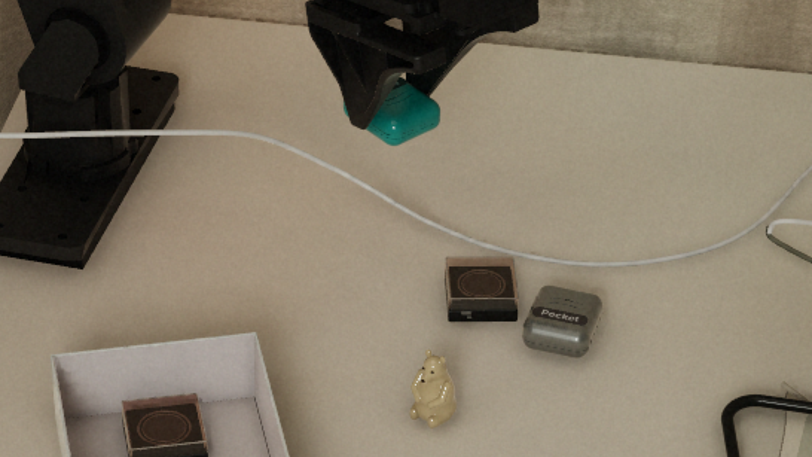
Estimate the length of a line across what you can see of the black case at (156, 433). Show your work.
Real size ≈ 4.4 cm
Edge pixels: (125, 437), (204, 428)
Apparent size = √((204 − 125)² + (437 − 428)²) = 80 px
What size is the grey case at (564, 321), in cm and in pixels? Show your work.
Real size ≈ 4.2 cm
Edge pixels: (528, 314), (597, 328)
Apparent size = √((597 − 528)² + (328 − 314)²) = 70 px
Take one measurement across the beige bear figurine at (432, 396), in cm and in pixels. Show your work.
Real size ≈ 4.3 cm
Edge pixels: (431, 428), (435, 355)
Apparent size = √((435 − 431)² + (428 − 355)²) = 73 px
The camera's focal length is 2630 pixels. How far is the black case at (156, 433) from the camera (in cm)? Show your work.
Distance from the camera = focal length × real size / apparent size = 2630 × 4.4 / 80 = 144.7 cm
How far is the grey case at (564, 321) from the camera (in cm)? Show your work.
Distance from the camera = focal length × real size / apparent size = 2630 × 4.2 / 70 = 157.8 cm
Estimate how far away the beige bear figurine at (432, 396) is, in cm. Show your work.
Distance from the camera = focal length × real size / apparent size = 2630 × 4.3 / 73 = 154.9 cm
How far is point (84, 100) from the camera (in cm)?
158.1
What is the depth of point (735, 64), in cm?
181.0
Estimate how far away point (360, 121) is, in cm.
153.3
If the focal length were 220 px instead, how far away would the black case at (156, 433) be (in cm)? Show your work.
Distance from the camera = focal length × real size / apparent size = 220 × 4.4 / 80 = 12.1 cm
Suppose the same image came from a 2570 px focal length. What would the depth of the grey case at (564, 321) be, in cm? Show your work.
Distance from the camera = focal length × real size / apparent size = 2570 × 4.2 / 70 = 154.2 cm
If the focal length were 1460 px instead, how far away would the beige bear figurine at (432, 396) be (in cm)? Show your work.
Distance from the camera = focal length × real size / apparent size = 1460 × 4.3 / 73 = 86.0 cm
